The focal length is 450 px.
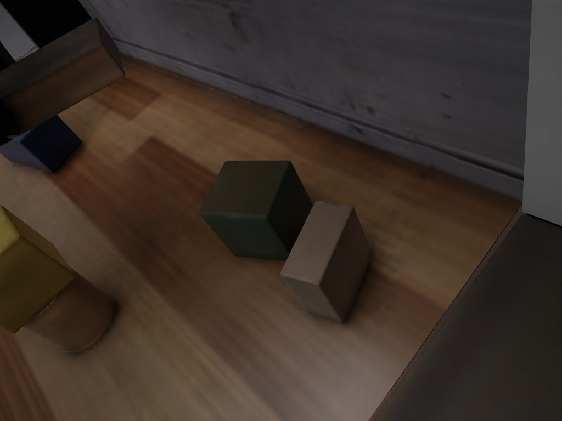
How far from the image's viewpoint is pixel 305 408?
0.141 metres

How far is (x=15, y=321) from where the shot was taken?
6.34 inches

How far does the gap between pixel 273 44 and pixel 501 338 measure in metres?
0.142

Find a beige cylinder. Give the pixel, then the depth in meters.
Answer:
[82, 301], 0.179 meters

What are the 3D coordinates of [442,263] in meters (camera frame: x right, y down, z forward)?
(0.055, 0.018, 0.153)

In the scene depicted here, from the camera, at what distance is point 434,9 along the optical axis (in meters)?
0.122

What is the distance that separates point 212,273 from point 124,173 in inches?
4.06

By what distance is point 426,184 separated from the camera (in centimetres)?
17.6

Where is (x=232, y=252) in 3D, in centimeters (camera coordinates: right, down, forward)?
(-2.0, 1.8, 18.6)

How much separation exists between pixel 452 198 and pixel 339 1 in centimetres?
8.0

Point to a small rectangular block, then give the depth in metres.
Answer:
(339, 259), 0.141 metres

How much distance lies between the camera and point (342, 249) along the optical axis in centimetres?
14.2

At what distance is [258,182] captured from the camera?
165 millimetres

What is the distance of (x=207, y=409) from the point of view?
15.2 centimetres

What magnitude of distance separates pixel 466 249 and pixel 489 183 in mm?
27

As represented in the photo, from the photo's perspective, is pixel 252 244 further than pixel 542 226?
Yes

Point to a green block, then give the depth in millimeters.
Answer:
[245,200], 162 millimeters

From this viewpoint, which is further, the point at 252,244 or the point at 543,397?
the point at 252,244

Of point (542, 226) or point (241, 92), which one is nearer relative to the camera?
point (542, 226)

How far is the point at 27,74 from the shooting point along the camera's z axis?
0.168 meters
